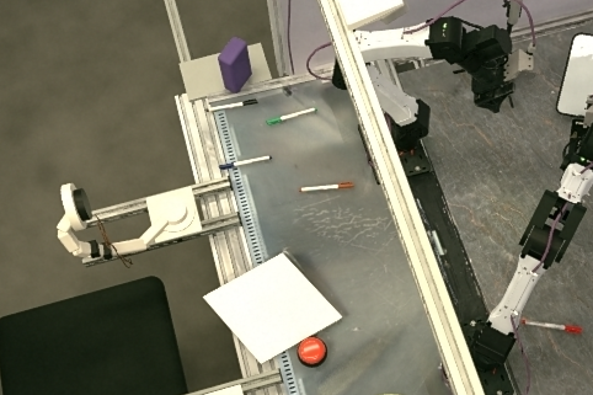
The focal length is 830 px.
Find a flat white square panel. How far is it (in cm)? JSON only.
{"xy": [250, 300], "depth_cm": 202.2}
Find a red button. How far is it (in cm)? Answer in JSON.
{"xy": [306, 352], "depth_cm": 194.1}
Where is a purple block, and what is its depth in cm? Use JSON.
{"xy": [230, 64], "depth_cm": 213.8}
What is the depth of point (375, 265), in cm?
205.9
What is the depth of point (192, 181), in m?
3.035
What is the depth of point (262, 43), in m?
3.271
